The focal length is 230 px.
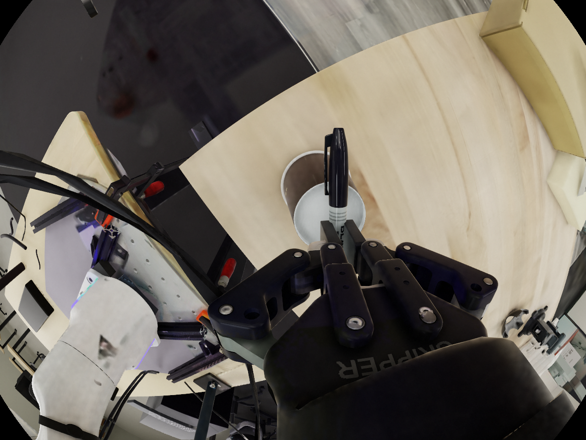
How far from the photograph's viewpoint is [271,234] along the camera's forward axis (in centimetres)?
31.5

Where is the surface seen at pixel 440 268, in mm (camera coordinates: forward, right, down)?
(96, 71, 24)

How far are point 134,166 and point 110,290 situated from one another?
1121 millimetres

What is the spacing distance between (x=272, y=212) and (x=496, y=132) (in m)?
0.375

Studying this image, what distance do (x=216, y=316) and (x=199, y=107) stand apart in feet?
3.914

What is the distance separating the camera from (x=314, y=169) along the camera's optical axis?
21.4 cm

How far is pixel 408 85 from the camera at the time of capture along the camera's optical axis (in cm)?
23.8

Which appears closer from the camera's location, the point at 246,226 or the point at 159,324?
the point at 246,226

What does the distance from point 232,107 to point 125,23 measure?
93.8 cm

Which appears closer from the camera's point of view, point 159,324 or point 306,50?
point 159,324

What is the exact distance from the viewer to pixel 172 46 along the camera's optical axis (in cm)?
87.1

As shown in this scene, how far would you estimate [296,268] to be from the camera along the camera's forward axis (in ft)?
0.352

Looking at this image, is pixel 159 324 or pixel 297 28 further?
pixel 297 28

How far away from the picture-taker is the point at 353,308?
7.2 cm

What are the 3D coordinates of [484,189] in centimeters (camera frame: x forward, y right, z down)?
(29.1, 31.1, -4.9)

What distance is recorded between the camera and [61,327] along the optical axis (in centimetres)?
43.6

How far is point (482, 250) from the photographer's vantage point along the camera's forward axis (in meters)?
0.335
